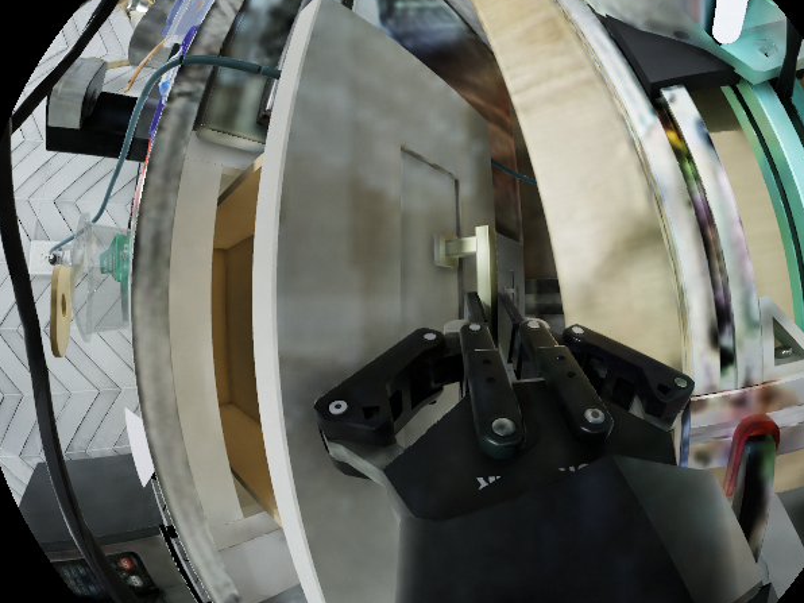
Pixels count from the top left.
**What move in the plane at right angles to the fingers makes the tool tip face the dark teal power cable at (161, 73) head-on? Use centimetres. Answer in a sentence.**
The move is 25.0 cm to the left and 18.5 cm up.

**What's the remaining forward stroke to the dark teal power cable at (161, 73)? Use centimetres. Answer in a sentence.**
The dark teal power cable at (161, 73) is 5.7 cm ahead.

